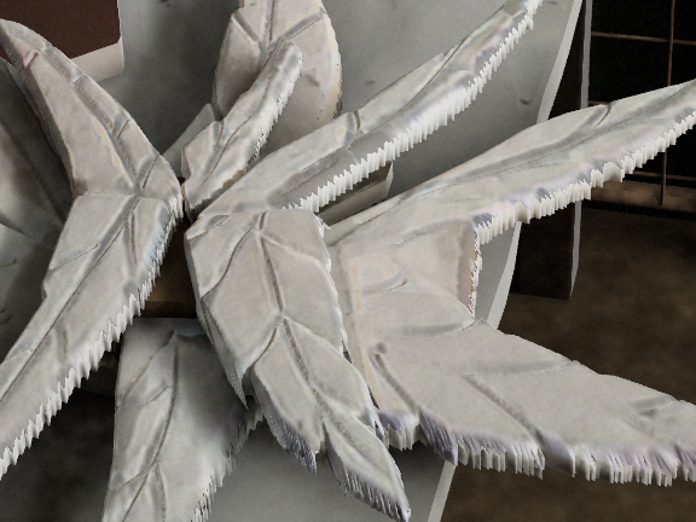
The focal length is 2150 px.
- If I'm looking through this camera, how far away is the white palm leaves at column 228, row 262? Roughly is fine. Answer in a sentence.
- The distance from the camera to the white palm leaves at column 228, row 262 is 70 cm.
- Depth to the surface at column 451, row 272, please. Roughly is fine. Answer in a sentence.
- The depth of the surface at column 451, row 272 is 72 cm.
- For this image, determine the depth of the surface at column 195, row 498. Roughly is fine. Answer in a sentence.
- The surface at column 195, row 498 is at a depth of 65 cm.
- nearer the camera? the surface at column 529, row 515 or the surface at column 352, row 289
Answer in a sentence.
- The surface at column 529, row 515 and the surface at column 352, row 289 differ in depth, and the closer of them is the surface at column 352, row 289.
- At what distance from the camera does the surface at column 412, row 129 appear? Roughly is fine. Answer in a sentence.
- From where the picture was taken, the surface at column 412, row 129 is about 76 cm away.
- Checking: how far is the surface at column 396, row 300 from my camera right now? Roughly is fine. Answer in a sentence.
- The z-distance from the camera to the surface at column 396, row 300 is 71 cm.
